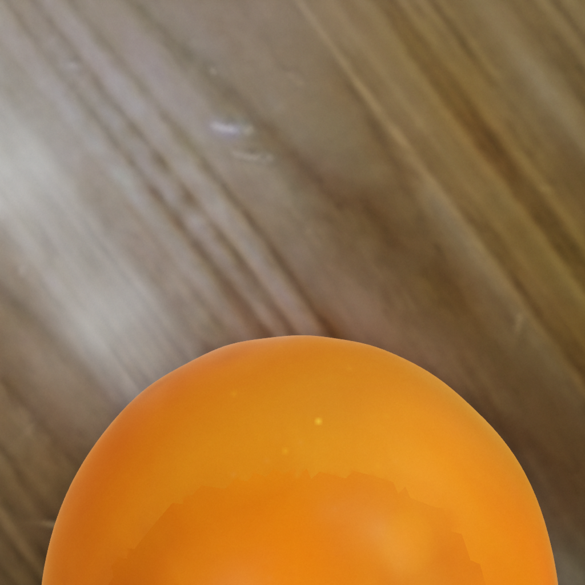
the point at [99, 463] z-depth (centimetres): 9.4
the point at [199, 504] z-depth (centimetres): 8.0
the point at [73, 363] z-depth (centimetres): 14.8
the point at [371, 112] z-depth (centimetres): 14.8
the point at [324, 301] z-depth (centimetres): 14.8
